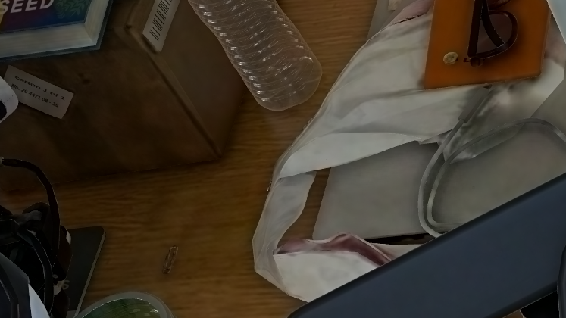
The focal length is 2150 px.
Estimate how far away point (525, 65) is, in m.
1.68
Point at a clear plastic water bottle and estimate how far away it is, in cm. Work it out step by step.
Position in the image: (267, 51)
Endpoints: (217, 39), (276, 0)
Span in the image = sqrt((276 - 217)**2 + (39 - 0)**2) = 71 px
Real span ~ 5.7 cm
Depth = focal length * real span / span in the image = 2150 * 5.7 / 71 = 172.6 cm
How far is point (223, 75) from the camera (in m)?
1.79
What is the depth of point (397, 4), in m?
1.81
